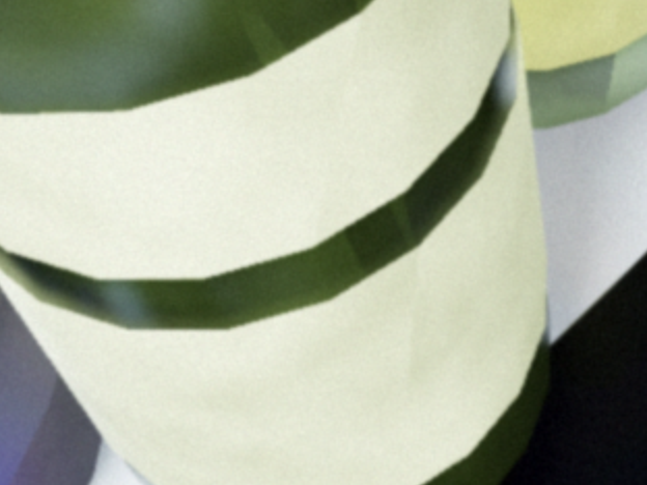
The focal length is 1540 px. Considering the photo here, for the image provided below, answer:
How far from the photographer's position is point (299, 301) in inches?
6.60

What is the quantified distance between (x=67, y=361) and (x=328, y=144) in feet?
0.200

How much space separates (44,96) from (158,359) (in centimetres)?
4.9

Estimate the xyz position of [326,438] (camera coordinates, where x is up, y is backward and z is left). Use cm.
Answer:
(-2.4, -19.4, 0.0)

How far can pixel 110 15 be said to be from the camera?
0.411ft

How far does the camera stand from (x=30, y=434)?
230mm

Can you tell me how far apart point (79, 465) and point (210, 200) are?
111mm

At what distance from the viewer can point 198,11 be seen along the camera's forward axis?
5.00 inches

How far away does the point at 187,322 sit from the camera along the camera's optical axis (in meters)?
0.169

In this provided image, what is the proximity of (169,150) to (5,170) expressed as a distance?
0.018m

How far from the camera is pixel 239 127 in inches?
5.51

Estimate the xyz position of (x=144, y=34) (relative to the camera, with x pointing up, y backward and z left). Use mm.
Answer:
(17, -128, 15)

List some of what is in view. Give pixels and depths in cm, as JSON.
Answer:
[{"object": "green bottle", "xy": [258, 144], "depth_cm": 14.2}]

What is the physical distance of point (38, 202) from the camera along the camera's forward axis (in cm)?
15.0

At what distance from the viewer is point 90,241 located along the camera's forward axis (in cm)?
15.5
